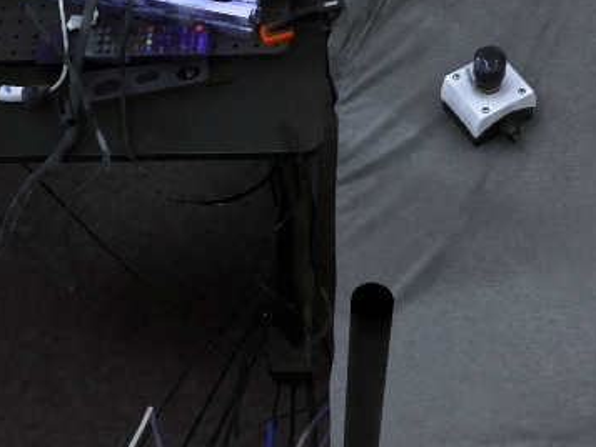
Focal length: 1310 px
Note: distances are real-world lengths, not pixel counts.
Find the distance between pixel x=343, y=129 and pixel x=60, y=271. Tell me briefly.
Pixel x=343, y=129 and pixel x=60, y=271 sit about 0.93 m from each other.

Find the distance between pixel x=383, y=384 and pixel x=266, y=84. Tell me briefly.
Pixel x=383, y=384 and pixel x=266, y=84 sit about 0.76 m from each other.

Find the distance between pixel x=515, y=392 and pixel x=147, y=135. Tell me briefly.
Pixel x=515, y=392 and pixel x=147, y=135 sit about 0.53 m from each other.

distance camera pixel x=147, y=135
Use a full sentence.
The estimated depth of pixel x=147, y=135 from the camera is 1.55 m.

Does the gap between the lens and pixel x=60, y=271 exceed 1 m?
yes

Tell me the distance between the camera and pixel x=383, y=384. Tell me briefly.
Pixel x=383, y=384 has a depth from the camera of 0.87 m.

